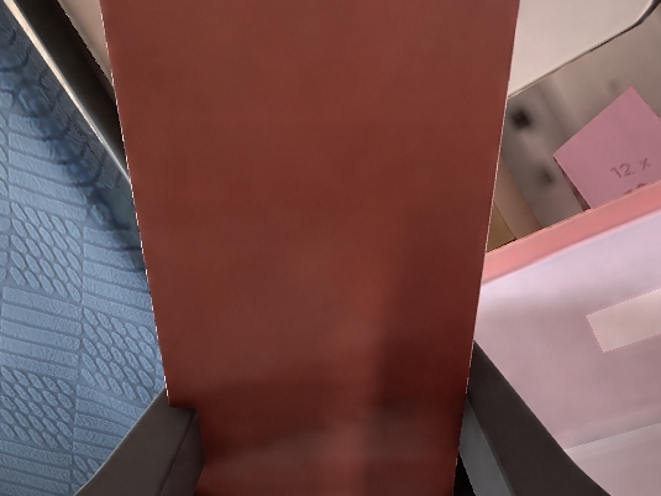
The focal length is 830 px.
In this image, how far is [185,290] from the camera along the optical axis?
8.3cm

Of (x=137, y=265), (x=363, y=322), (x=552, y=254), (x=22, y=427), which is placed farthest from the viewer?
(x=22, y=427)

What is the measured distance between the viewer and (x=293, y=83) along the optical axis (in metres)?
0.07

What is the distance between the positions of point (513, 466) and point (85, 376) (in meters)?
0.53

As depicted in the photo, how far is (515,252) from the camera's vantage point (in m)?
0.43

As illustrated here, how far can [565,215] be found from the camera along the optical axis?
144.6 centimetres

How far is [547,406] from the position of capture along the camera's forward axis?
450 millimetres

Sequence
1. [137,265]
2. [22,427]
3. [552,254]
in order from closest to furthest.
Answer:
1. [552,254]
2. [137,265]
3. [22,427]

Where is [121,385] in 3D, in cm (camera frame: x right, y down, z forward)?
(-14.1, 9.3, 56.3)

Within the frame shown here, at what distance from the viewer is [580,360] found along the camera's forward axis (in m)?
0.43

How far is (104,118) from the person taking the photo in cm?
49.1

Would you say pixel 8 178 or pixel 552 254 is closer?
pixel 552 254

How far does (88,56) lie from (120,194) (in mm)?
96

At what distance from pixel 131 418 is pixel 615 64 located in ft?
3.49

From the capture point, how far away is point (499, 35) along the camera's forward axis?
0.07 meters

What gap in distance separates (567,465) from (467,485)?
27 mm

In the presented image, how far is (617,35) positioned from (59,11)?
1.022ft

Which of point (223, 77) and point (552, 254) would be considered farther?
point (552, 254)

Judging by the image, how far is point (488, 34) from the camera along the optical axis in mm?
66

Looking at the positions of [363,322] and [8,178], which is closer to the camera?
[363,322]

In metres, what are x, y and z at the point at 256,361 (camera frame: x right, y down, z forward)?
(-0.008, 0.012, 0.090)

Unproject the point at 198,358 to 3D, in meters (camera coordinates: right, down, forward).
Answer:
(-0.014, 0.012, 0.089)
